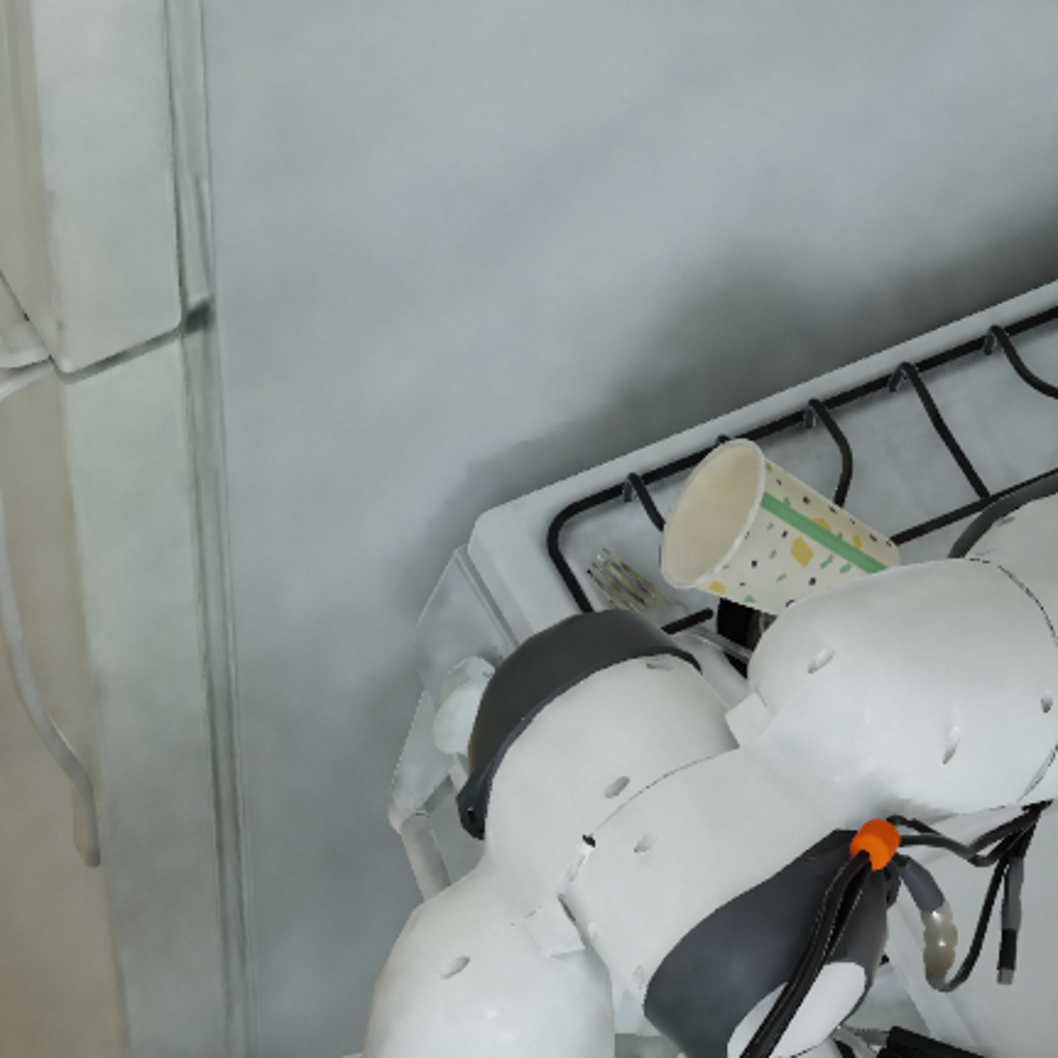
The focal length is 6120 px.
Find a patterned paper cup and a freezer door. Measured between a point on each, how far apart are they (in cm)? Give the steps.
Patterned paper cup: pixel (731, 537), depth ≈ 340.1 cm
Freezer door: pixel (47, 209), depth ≈ 311.3 cm
Gap in the image plane ≈ 40.6 cm
Depth gap = 340.1 − 311.3 = 28.8 cm
Total distance = √(gap in the image plane² + depth gap²) = √(40.6² + 28.8²) = 49.8 cm
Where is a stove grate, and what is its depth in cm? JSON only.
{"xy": [843, 444], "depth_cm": 344.4}
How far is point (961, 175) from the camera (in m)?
3.50
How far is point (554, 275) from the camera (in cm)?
338.1
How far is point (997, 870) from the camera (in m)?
2.71
